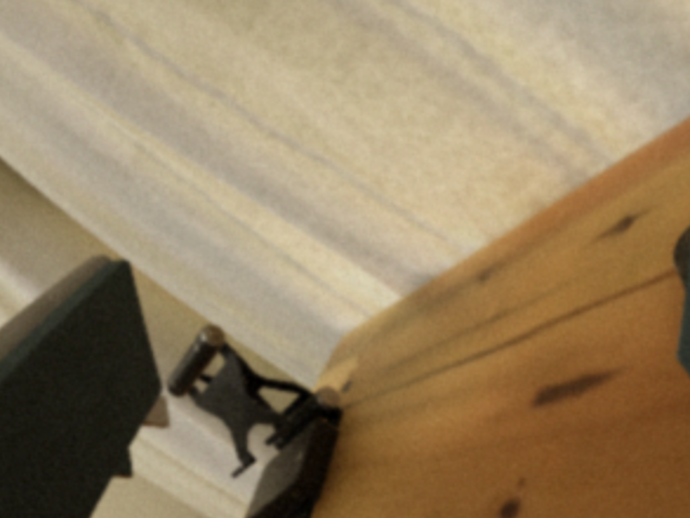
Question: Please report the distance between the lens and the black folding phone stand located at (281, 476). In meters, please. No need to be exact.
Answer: 0.44

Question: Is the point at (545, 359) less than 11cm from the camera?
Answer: no

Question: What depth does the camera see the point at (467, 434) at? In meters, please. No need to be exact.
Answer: 0.29

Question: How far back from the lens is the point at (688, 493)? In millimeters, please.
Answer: 145

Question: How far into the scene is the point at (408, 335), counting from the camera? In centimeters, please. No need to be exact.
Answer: 47

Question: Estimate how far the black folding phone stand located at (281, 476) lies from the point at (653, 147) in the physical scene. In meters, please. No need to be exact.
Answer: 0.35

